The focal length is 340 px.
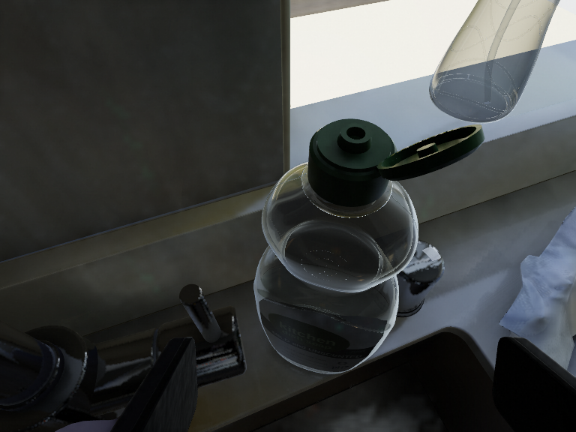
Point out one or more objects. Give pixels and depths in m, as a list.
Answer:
- clear pump soap dispenser (515, 32): 0.237 m
- soap bottle (312, 283): 0.148 m

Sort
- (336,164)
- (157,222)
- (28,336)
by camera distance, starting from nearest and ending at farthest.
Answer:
(336,164) → (28,336) → (157,222)

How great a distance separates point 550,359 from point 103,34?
0.620ft

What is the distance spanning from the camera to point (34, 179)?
0.598 ft

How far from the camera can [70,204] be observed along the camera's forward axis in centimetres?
20.3

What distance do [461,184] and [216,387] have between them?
11.10 inches

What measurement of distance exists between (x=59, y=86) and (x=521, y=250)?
394mm

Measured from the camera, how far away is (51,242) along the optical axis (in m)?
0.22

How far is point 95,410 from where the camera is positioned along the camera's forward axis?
0.600ft

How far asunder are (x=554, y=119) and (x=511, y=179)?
0.07 m

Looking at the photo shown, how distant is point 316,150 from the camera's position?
0.11 metres

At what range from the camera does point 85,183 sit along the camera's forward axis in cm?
19.6

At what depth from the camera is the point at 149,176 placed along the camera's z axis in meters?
0.21

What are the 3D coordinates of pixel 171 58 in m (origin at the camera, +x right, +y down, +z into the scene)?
(-0.055, -0.075, 0.160)

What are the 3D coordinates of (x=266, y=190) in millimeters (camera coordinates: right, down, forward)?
(-16, -19, 251)

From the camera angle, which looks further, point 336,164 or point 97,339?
point 97,339

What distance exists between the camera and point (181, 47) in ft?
0.52

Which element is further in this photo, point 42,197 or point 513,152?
point 513,152
